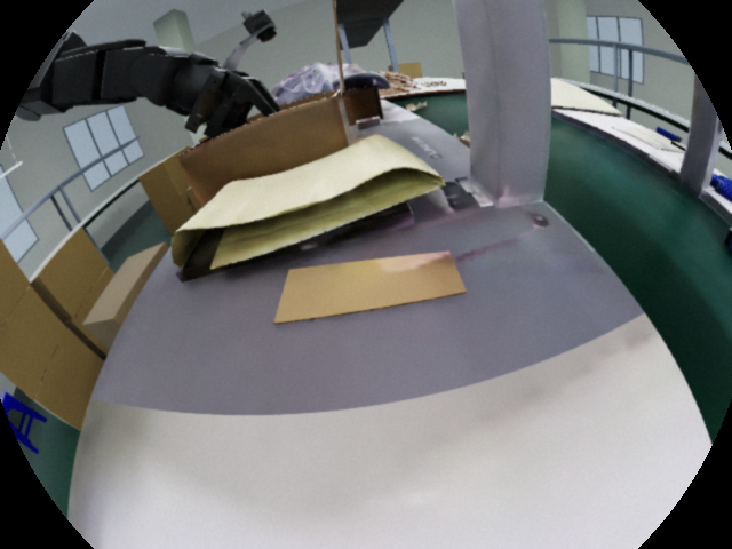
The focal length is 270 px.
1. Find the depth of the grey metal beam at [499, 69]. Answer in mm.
Approx. 94mm.
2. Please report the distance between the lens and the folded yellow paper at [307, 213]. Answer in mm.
Approx. 159mm.
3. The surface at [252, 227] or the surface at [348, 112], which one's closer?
The surface at [252, 227].
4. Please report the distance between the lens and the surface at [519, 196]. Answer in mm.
Approx. 143mm.
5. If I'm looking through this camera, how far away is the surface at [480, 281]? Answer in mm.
Approx. 110mm.
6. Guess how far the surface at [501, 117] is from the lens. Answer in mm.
Approx. 111mm.
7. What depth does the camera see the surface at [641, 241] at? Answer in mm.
Approx. 116mm.
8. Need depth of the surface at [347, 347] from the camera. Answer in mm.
Approx. 100mm.
